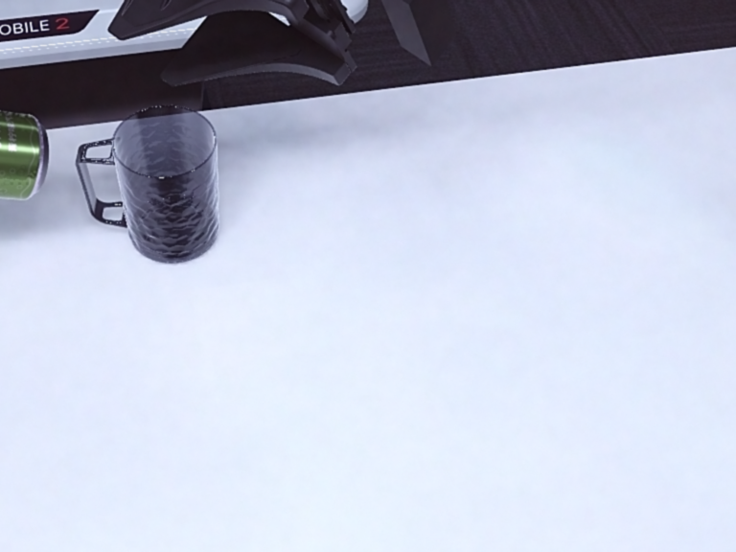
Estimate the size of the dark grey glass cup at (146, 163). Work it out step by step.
Physical span ~ 11.7 cm
Opposite edges: (144, 108), (150, 259)
Apparent span = sqrt((150 - 144)**2 + (259 - 108)**2) = 151 px
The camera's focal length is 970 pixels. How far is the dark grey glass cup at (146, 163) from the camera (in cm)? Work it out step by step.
Depth = focal length * physical span / apparent span = 970 * 11.7 / 151 = 75.2 cm
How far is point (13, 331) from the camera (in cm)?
72.2
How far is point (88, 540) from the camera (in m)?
0.623
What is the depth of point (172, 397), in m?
0.690
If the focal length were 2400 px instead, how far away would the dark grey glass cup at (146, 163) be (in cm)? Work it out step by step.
Depth = focal length * physical span / apparent span = 2400 * 11.7 / 151 = 186.0 cm
